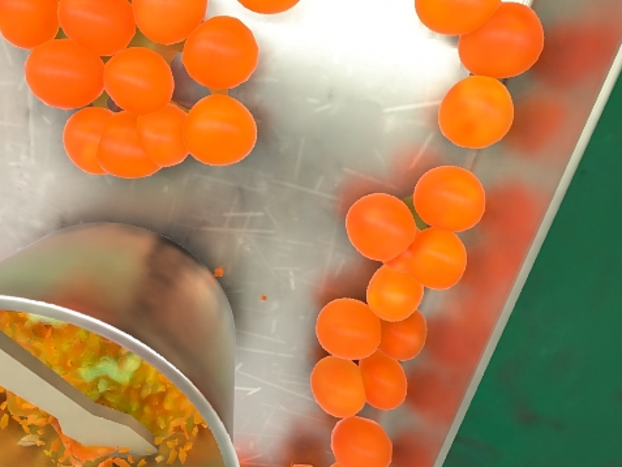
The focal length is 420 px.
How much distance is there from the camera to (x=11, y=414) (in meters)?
0.227

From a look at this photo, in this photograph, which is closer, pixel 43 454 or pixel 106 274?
pixel 106 274

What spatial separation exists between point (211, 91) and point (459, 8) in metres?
0.108

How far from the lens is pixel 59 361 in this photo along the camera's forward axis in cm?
20.6

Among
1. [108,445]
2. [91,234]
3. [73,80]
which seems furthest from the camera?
[108,445]

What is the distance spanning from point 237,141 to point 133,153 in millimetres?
44

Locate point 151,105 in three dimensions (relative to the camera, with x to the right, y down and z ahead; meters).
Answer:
(-0.065, -0.053, 0.161)

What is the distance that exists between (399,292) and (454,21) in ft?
0.387

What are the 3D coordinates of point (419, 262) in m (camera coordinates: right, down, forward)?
(0.047, 0.011, 0.194)

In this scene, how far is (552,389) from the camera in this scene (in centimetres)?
143.1

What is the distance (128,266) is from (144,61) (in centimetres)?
8.3

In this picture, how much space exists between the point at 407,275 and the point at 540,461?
1.683 m

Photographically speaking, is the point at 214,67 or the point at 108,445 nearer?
the point at 214,67

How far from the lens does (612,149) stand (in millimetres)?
1099

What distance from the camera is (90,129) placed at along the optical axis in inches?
6.47

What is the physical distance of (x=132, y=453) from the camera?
0.774 feet

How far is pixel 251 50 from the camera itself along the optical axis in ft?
0.523

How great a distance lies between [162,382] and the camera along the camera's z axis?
22.5 centimetres

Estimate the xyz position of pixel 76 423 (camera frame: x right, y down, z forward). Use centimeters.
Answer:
(-10.6, 8.3, 19.2)

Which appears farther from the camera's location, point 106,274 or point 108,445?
point 108,445

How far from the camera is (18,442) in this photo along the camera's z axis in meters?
0.223

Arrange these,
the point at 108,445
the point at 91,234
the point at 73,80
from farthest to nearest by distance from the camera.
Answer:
1. the point at 108,445
2. the point at 91,234
3. the point at 73,80

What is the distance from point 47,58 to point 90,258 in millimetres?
82
